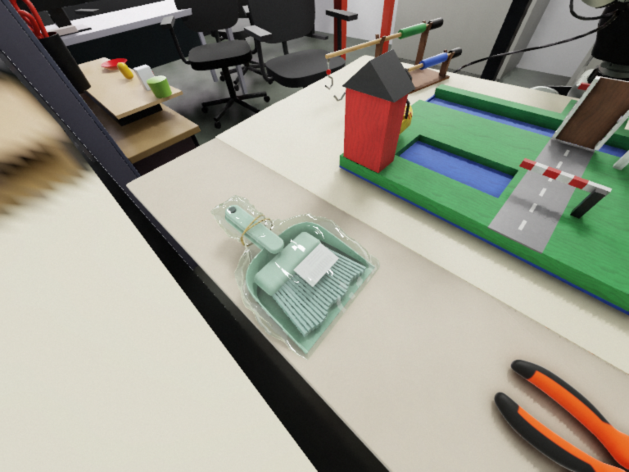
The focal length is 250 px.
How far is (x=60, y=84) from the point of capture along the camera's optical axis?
2.056 ft

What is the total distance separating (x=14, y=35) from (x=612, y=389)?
3.723 feet

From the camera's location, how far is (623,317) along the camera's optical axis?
10.31 inches

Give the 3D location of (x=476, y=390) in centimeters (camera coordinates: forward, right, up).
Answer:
(23.2, 15.1, -14.4)

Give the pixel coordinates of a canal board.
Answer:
(516, 178)

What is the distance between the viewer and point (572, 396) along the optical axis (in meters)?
0.21

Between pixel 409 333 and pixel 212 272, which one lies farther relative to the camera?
pixel 212 272

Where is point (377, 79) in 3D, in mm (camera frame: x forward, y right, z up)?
(301, 76, 189)

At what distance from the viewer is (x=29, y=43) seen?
56.2 centimetres

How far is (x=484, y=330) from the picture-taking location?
264 mm

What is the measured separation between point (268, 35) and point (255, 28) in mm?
186

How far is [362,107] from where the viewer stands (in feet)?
1.12

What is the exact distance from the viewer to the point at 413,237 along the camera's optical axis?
1.126 feet

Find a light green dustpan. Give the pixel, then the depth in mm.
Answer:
(300, 301), 269 mm

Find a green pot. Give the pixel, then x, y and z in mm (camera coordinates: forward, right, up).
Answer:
(162, 88), at (1045, -638, 618)

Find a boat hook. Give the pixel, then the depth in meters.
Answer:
[425, 65], 0.585 meters

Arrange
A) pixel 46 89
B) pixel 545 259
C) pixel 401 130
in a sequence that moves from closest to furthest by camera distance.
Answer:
pixel 545 259 → pixel 401 130 → pixel 46 89

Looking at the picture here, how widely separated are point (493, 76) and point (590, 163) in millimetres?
1210

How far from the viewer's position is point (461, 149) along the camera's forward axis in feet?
1.37

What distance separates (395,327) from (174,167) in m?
0.48

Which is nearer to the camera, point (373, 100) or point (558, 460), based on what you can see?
point (558, 460)
